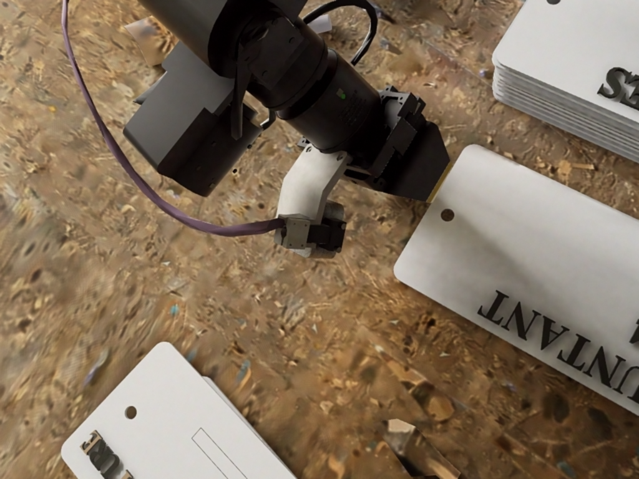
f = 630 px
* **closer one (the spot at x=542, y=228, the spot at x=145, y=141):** the spot at x=145, y=141
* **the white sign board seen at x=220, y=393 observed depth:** 50.0 cm
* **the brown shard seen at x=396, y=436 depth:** 47.0 cm
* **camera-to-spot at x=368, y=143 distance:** 42.6 cm
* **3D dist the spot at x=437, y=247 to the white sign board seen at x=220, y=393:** 20.7 cm
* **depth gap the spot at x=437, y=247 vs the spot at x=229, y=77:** 16.3 cm
